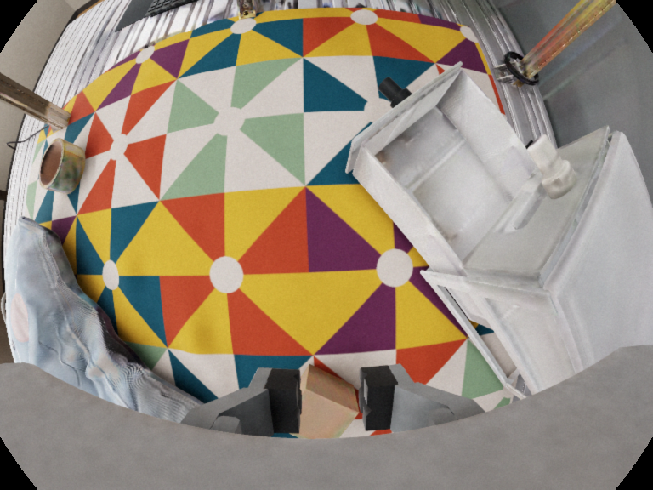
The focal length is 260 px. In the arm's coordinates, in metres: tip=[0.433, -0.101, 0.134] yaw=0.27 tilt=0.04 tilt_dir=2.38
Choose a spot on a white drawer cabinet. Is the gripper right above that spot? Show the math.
White drawer cabinet: pixel (551, 211)
Going straight down, the gripper lands at: (327, 298)
Gap right in the picture: about 0.139 m
Gap up in the picture: about 0.071 m
Picture right, in the arm's axes = (cos(yaw), sin(yaw)) = (cos(0.27), sin(0.27)) = (0.964, 0.267)
Picture up, in the arm's axes = (-sin(yaw), cos(yaw)) = (-0.267, 0.964)
Move = gap right * picture right + gap up * picture up = 0.139 * (0.964, 0.267) + 0.071 * (-0.267, 0.964) = (0.115, 0.106) m
Target = tip + move = (0.433, -0.101) + (0.115, 0.106) = (0.548, 0.005) m
Length of the move = sqrt(0.115^2 + 0.106^2) = 0.156 m
Lined up (within 0.02 m)? 0.156 >= 0.02, so no
